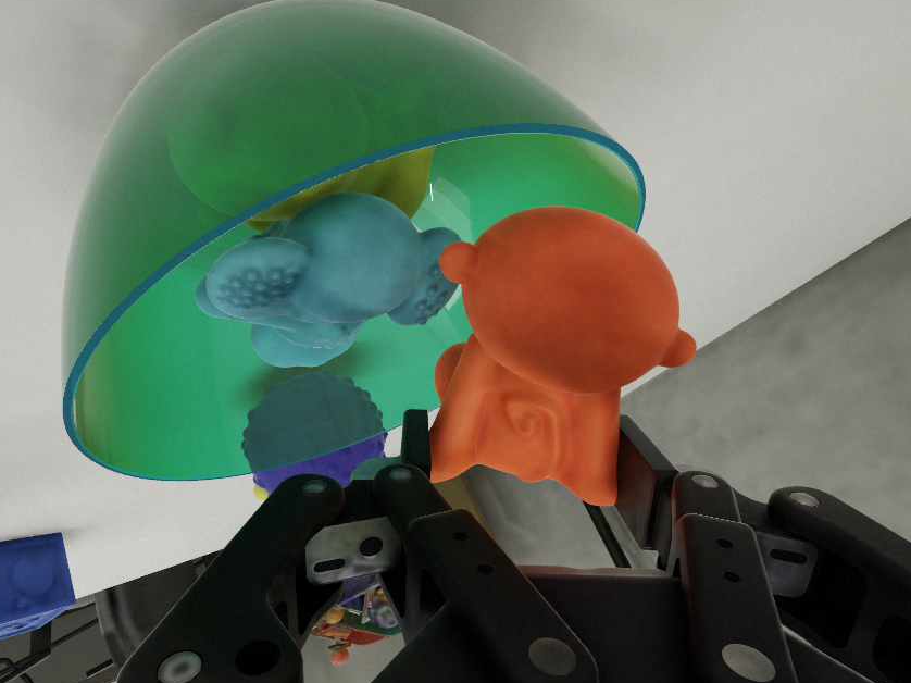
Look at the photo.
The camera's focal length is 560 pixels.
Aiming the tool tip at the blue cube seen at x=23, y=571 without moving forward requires 294mm to the left and 179mm down.
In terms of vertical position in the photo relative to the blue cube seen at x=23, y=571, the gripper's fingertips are further up.
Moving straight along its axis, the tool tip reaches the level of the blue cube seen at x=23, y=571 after 153mm.
